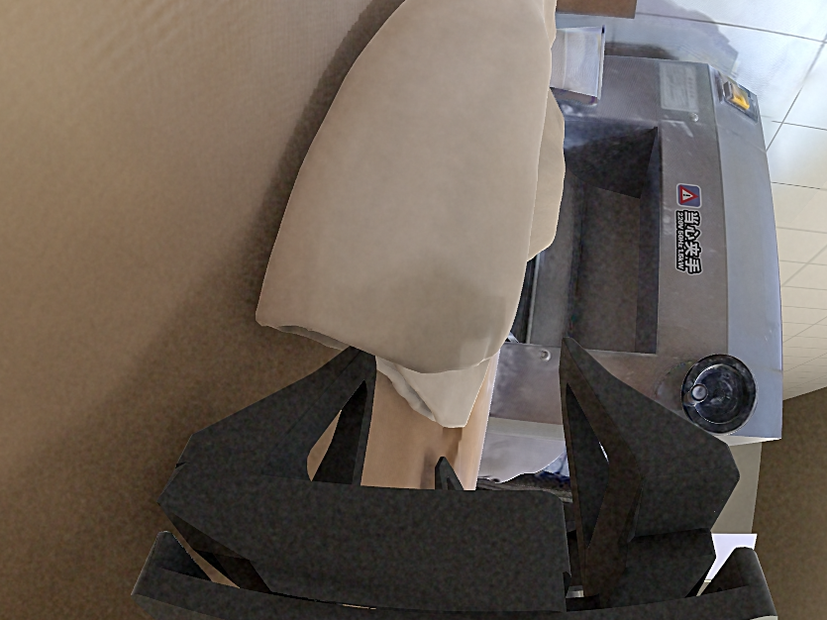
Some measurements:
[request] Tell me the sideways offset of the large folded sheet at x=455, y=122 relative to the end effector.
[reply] left 0.003 metres
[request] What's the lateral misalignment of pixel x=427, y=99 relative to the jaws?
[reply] left 0.010 metres
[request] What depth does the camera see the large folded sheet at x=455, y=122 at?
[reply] 0.143 metres
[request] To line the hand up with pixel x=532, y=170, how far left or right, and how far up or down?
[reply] right 0.023 metres, up 0.038 metres
